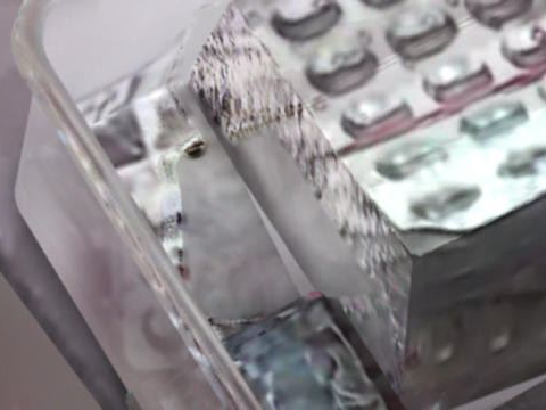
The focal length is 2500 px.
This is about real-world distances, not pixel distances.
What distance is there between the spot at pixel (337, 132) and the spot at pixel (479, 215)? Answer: 3.8 cm
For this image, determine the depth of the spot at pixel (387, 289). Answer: 58.1 cm
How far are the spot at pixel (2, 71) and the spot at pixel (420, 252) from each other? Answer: 12.0 cm
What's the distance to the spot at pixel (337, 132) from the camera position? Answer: 57.4 cm
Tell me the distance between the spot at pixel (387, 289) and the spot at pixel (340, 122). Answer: 4.1 cm
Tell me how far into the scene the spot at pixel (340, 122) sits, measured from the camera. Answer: 57.5 cm
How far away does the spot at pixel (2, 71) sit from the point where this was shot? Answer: 61.5 cm
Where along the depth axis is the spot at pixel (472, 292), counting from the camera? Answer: 58.4 cm
